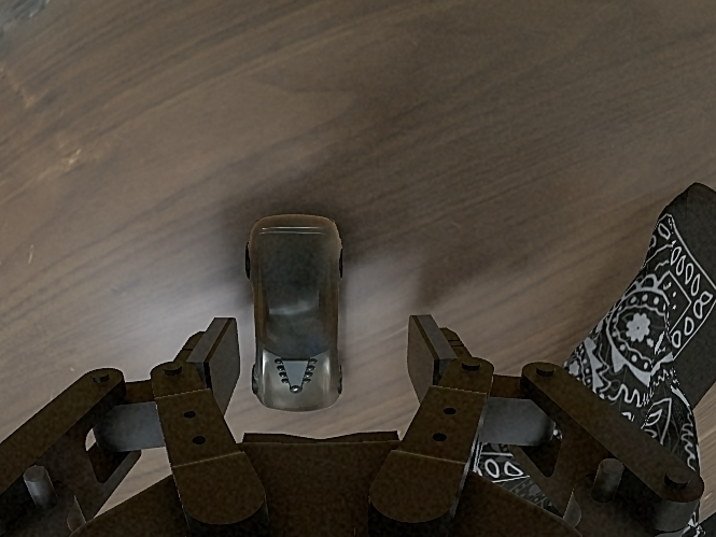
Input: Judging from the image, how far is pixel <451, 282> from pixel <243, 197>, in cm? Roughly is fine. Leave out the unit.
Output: 9
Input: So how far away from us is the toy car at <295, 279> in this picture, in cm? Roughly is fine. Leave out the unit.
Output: 16
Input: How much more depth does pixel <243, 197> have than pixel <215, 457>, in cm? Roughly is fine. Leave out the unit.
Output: 10
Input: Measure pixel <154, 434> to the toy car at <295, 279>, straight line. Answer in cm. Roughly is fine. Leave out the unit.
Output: 7
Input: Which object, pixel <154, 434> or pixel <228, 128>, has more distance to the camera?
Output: pixel <228, 128>
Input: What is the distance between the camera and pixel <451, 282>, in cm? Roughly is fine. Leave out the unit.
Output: 18
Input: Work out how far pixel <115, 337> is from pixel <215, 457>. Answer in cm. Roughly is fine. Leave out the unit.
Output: 14
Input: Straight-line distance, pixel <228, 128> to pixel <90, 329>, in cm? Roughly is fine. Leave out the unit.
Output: 10
